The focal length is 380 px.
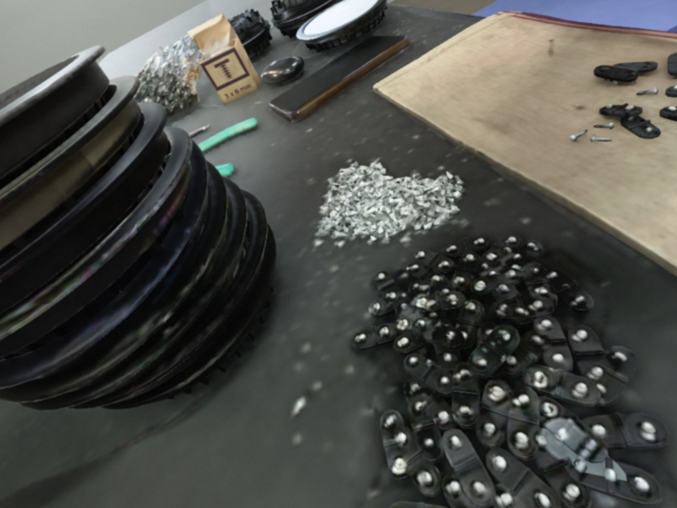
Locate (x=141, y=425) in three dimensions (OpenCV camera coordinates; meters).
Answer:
(-0.105, 0.089, 0.212)

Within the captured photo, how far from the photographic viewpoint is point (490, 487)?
13.6 centimetres

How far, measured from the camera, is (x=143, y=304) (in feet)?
0.47

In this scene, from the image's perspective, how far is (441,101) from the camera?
30.0 centimetres

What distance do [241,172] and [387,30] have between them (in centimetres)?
29.3

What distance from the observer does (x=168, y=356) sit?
171 mm

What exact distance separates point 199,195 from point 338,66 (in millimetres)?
342

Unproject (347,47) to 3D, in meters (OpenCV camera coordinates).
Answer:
(0.012, -0.283, 0.492)

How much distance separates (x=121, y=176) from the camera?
120mm

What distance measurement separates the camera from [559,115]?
0.785 feet

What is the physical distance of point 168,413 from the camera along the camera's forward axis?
0.21 meters

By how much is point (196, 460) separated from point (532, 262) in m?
0.18

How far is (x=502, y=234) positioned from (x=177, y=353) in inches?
6.57

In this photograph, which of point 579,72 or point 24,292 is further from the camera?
point 579,72

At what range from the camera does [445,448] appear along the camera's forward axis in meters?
0.15

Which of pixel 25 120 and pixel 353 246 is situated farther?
pixel 353 246

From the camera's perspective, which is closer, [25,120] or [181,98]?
[25,120]

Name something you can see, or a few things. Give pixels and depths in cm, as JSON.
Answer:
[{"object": "black phone", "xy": [360, 67], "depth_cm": 39.8}]
